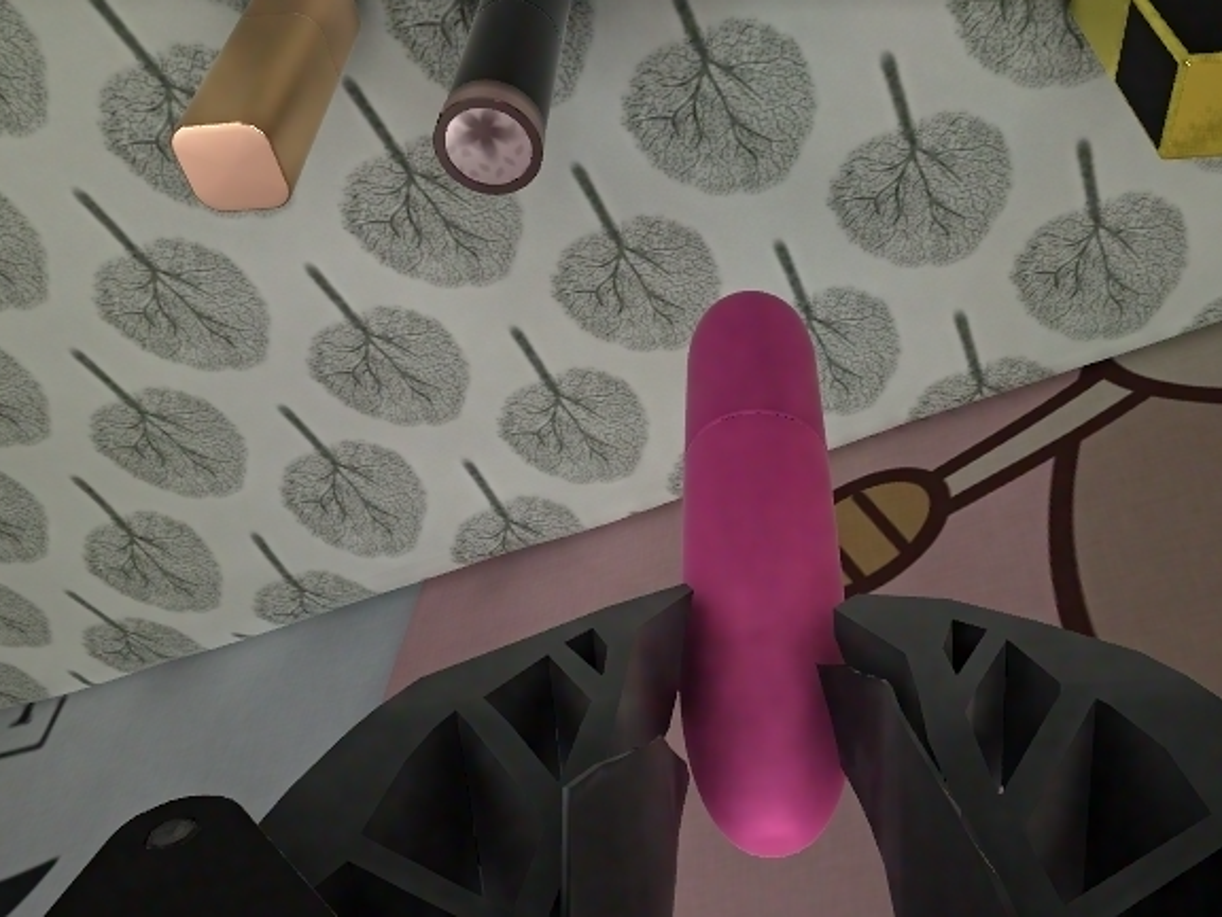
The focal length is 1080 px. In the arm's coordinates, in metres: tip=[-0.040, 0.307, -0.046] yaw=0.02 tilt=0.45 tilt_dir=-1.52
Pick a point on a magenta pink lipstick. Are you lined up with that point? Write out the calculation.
Magenta pink lipstick: pixel (735, 351)
Where the gripper would land: (762, 601)
Offset right in the image ≈ -0.002 m
Offset up in the image ≈ 0.009 m
Image right, in the arm's axes = (cos(yaw), sin(yaw)) = (cos(0.02), sin(0.02)) = (1.000, 0.020)
Image up, in the arm's axes = (-sin(yaw), cos(yaw)) = (-0.020, 1.000)
Move = offset right × image right + offset up × image up = -0.002 × (1.000, 0.020) + 0.009 × (-0.020, 1.000) = (-0.002, 0.009) m
Target = tip + move = (-0.040, 0.307) + (-0.002, 0.009) = (-0.042, 0.316) m
Distance to move = √((-0.002)² + 0.009²) = 0.009 m
Lined up (within 0.02 m)? 0.009 < 0.02, so yes
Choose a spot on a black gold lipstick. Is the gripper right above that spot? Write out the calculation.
Black gold lipstick: pixel (1110, 20)
Where the gripper would land: (762, 601)
Offset right in the image ≈ 0.085 m
Offset up in the image ≈ -0.003 m
Image right, in the arm's axes = (cos(yaw), sin(yaw)) = (cos(0.02), sin(0.02)) = (1.000, 0.020)
Image up, in the arm's axes = (-sin(yaw), cos(yaw)) = (-0.020, 1.000)
Move = offset right × image right + offset up × image up = 0.085 × (1.000, 0.020) + (-0.003) × (-0.020, 1.000) = (0.085, -0.001) m
Target = tip + move = (-0.040, 0.307) + (0.085, -0.001) = (0.045, 0.306) m
Distance to move = √(0.085² + (-0.001)²) = 0.085 m
Lined up (within 0.02 m)? 0.085 ≥ 0.02, so no
